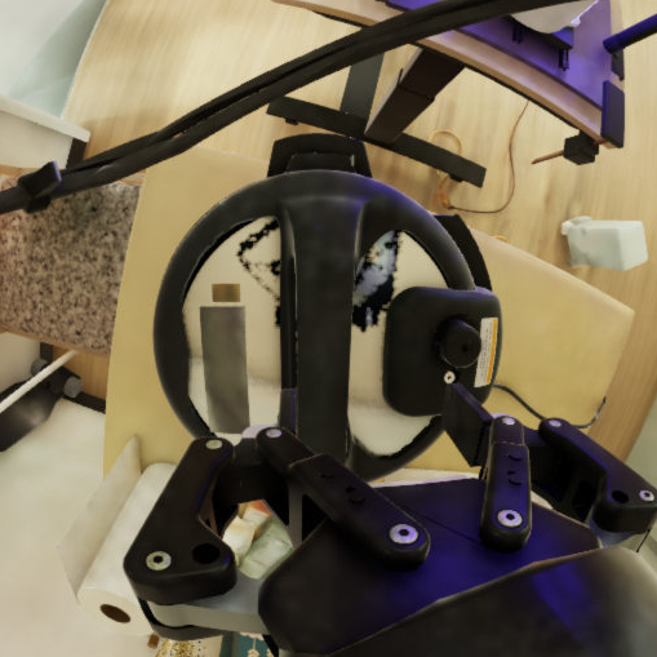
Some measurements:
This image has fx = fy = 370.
Question: How far forward until the jaws are level with the surface at [289, 186]?
Answer: 101mm.

Question: To point the jaws dead-on at the surface at [289, 186], how much should they move horizontally and vertically in the gripper frame?
Answer: 37mm left, 106mm up.

Question: Hey, is the surface at [318, 311] within 40mm of your fingertips right now?
Answer: Nope.

Question: What two moves in the plane at right angles to the fingers would put the TCP in line with the surface at [174, 284]?
Answer: 118mm left, 40mm up.

Question: What forward distance along the gripper's axis separates the fingertips from the surface at [174, 284]?
Answer: 100mm.

